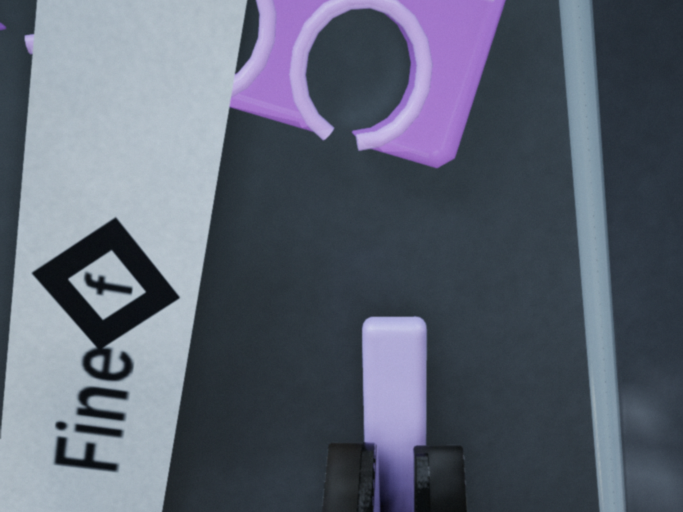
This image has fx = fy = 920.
Operator: Lateral shift needed to align the end effector with the purple toe separator?
Robot: right: 0.8 cm
Operator: distance from camera to the purple toe separator?
Robot: 12.0 cm
